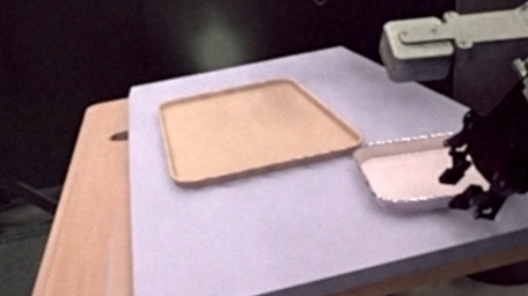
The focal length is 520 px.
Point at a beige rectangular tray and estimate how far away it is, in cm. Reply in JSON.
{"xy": [297, 123], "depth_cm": 80.5}
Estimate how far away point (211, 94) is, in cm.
98.7
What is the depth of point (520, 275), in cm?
91.8
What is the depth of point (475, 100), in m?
0.826
